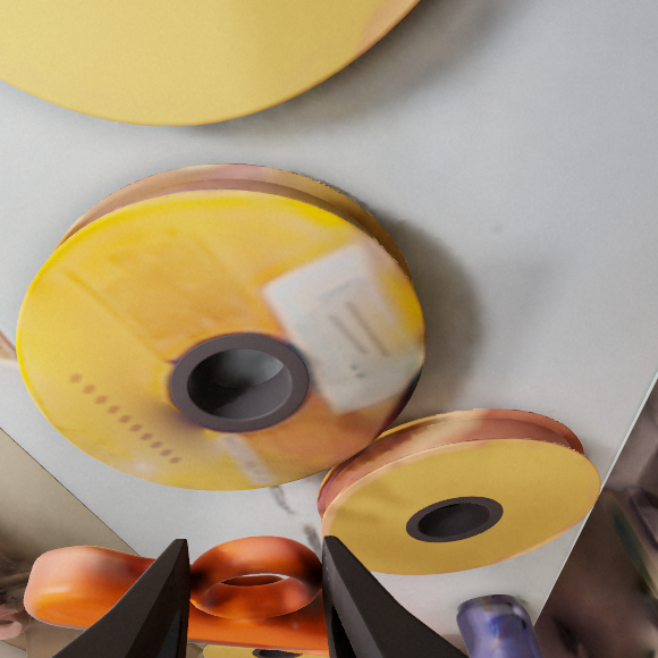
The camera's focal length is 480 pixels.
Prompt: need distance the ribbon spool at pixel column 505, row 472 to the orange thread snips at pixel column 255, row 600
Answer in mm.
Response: 121 millimeters

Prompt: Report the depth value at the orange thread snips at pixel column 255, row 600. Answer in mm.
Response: 115 millimeters

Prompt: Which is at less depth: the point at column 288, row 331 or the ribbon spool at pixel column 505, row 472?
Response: the point at column 288, row 331

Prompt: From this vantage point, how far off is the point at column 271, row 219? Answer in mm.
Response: 112 millimeters

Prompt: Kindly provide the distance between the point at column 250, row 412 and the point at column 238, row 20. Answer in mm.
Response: 105 millimeters

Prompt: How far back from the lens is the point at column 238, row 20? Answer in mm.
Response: 90 millimeters

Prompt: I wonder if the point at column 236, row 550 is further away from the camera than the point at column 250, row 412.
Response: no

